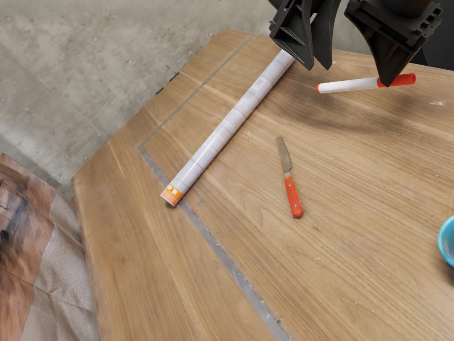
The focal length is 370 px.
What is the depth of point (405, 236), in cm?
46.7
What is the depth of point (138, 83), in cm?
126.0
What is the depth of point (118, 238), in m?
0.856
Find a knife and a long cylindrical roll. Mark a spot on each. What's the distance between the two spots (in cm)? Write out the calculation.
Knife: at (283, 153), depth ≈ 69.9 cm
Long cylindrical roll: at (174, 188), depth ≈ 78.6 cm
Offset in the image plane ≈ 22.8 cm
Depth offset = 78.6 - 69.9 = 8.7 cm
Total distance = √(offset in the image plane² + depth offset²) = √(22.8² + 8.7²) = 24.4 cm
